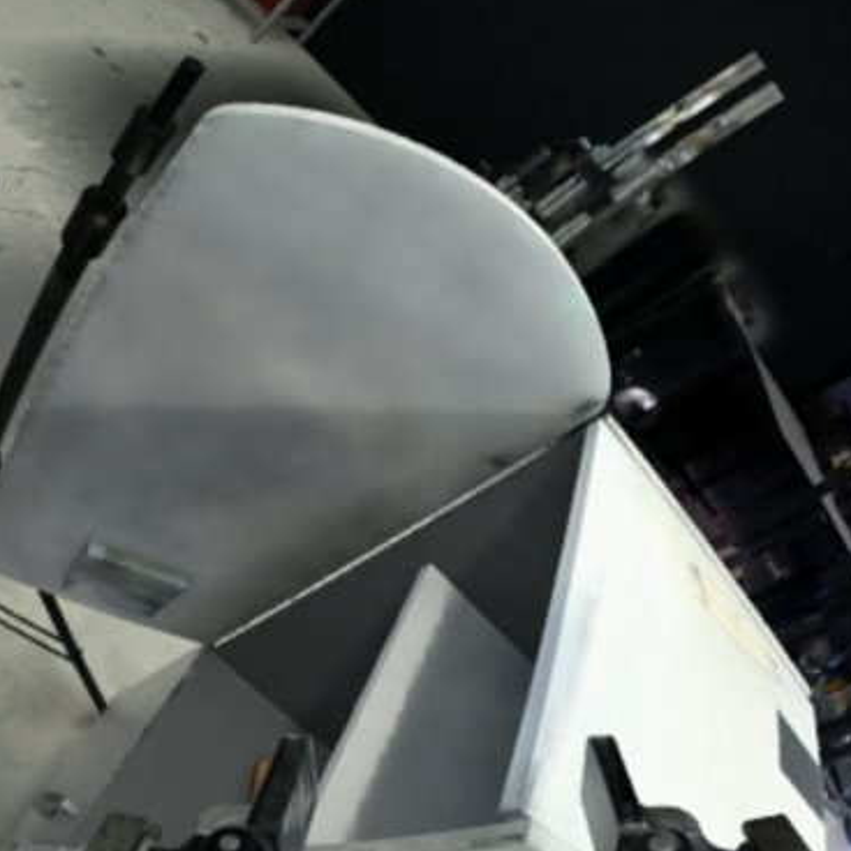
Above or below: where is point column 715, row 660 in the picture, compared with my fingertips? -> Above
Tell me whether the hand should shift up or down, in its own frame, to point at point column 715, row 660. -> Down
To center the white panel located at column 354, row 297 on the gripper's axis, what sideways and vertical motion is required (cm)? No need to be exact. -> Left by 4 cm, up by 12 cm
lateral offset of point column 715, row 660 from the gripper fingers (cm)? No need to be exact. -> Right by 14 cm
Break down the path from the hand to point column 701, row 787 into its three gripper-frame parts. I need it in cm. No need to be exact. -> Right by 11 cm, down by 9 cm, forward by 7 cm
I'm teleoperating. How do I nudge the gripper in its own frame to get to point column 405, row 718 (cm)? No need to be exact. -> Left by 3 cm, down by 12 cm, forward by 19 cm
